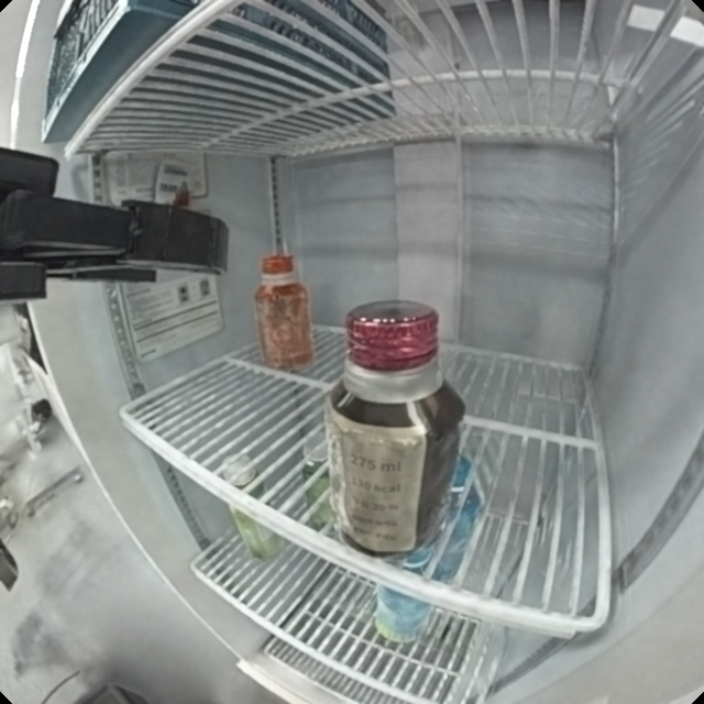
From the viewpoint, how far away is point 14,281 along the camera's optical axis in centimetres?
6.9

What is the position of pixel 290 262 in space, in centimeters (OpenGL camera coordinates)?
(-6.7, 9.9, -35.8)

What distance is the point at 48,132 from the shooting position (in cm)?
14.9

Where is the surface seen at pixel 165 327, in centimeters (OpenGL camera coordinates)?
(-22.2, 2.9, -35.9)

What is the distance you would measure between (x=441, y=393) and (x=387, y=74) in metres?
0.347

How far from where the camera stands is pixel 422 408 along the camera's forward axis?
0.126m

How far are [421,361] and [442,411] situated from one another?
0.074 ft

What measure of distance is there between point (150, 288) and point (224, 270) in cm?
22.9

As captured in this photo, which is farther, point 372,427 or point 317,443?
point 317,443

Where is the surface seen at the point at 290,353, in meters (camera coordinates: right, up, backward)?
(-0.069, -0.002, -0.375)

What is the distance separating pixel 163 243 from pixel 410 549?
18.2cm

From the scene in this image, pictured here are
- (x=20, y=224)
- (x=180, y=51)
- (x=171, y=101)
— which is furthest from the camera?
(x=171, y=101)

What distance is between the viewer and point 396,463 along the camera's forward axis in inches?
4.94

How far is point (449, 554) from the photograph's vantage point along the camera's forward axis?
35.0cm

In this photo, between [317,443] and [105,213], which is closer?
[105,213]

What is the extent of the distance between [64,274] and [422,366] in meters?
0.196

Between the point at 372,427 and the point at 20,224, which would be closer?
the point at 20,224

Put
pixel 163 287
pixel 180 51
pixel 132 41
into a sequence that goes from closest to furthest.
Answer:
1. pixel 132 41
2. pixel 180 51
3. pixel 163 287

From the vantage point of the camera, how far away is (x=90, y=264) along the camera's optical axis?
0.355 feet

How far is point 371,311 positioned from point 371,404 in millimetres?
36

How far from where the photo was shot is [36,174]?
0.069 m

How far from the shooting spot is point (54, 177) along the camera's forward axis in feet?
0.254

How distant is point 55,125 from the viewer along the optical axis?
14.4cm
